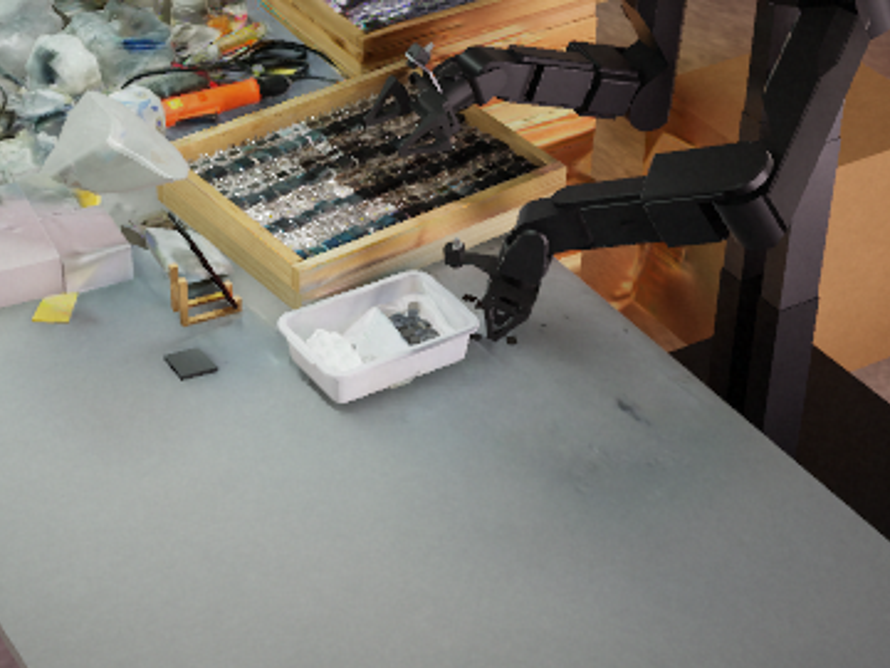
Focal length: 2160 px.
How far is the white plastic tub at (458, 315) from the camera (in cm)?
297.5
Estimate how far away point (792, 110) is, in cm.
269.5
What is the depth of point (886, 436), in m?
3.642
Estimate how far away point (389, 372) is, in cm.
287.6
